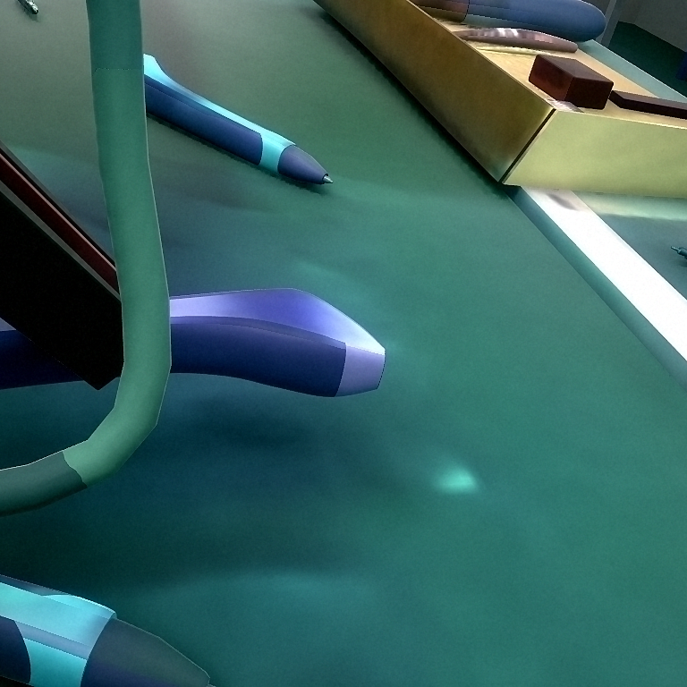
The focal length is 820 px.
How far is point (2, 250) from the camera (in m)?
0.188
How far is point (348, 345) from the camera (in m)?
0.248
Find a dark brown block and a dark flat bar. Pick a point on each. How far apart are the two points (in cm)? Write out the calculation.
Dark brown block: pixel (545, 70), depth ≈ 70.8 cm
Dark flat bar: pixel (626, 97), depth ≈ 72.9 cm
Gap across the image ≈ 7.9 cm
Depth gap = 72.9 − 70.8 = 2.1 cm
Distance = √(gap across the image² + depth gap²) = √(7.9² + 2.1²) = 8.2 cm
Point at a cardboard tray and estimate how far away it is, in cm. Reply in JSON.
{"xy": [513, 146], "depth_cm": 50.5}
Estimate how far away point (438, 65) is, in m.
0.594
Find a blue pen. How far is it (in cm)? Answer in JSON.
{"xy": [216, 131], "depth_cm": 47.2}
